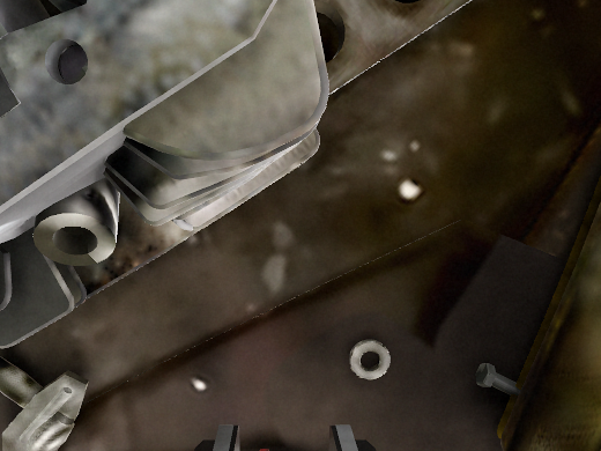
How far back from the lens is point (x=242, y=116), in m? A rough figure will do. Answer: About 0.10 m
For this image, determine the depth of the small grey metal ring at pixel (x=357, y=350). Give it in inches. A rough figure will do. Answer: About 8 in
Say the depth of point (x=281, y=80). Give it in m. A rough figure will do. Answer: About 0.10 m
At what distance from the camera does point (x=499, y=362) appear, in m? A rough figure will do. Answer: About 0.20 m
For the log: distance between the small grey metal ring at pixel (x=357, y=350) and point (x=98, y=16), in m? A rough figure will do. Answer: About 0.14 m
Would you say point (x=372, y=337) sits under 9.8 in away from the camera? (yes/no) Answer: Yes
